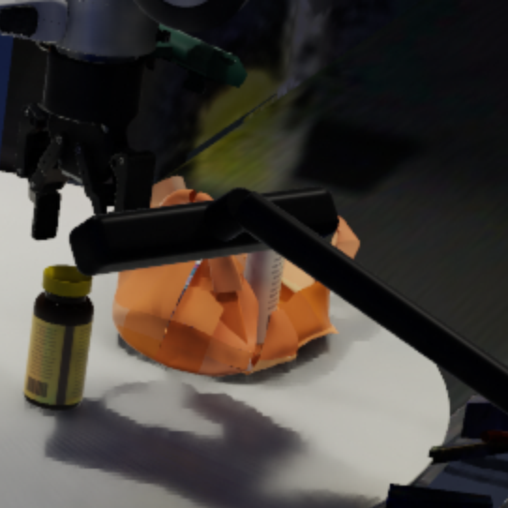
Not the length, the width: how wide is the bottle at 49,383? I'd say 5 centimeters.
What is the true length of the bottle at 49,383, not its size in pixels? Around 9 centimeters, longest side.
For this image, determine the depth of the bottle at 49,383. Around 236 centimeters.
